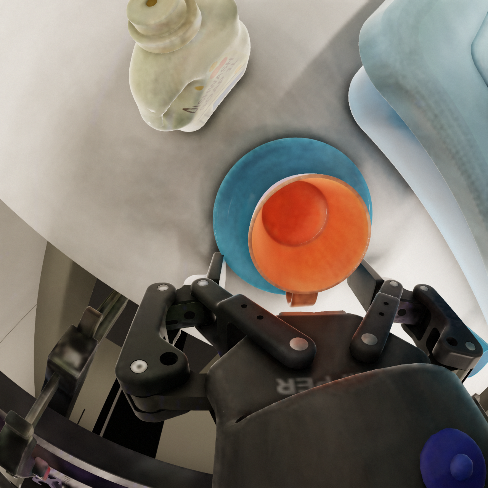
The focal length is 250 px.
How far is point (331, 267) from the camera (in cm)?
12.8
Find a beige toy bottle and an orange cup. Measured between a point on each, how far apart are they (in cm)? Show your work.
Beige toy bottle: at (163, 72), depth ~ 5.7 cm
Orange cup: at (299, 249), depth ~ 15.0 cm
Difference in the image plane ~ 7.7 cm
Depth difference = 15.0 - 5.7 = 9.3 cm
Straight-line distance = sqrt(difference in the image plane**2 + depth difference**2) = sqrt(7.7**2 + 9.3**2) = 12.1 cm
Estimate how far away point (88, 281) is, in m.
1.03
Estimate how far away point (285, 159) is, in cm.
13.5
